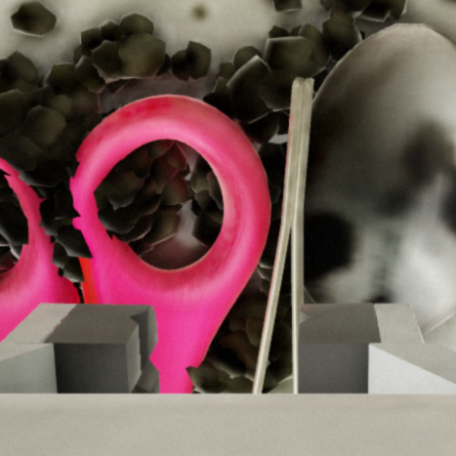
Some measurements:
- Along the approach vector, what's the offset from the TCP to point (x=405, y=266)?
- 0.020 m.
- Please say if point (x=381, y=277) is on the left or right of the tool.
1. right
2. left
- 1
- Compute the distance from the fingertips to the pink handled scissors at (x=183, y=294).
- 0.018 m.
- Need to align with the tweezers at (x=293, y=205): what's my horizontal and vertical correction?
- 0.008 m right, then 0.019 m up.
- Depth of the tweezers at (x=293, y=205) from the viewer?
1. 0.121 m
2. 0.070 m
3. 0.208 m
4. 0.358 m
- 1
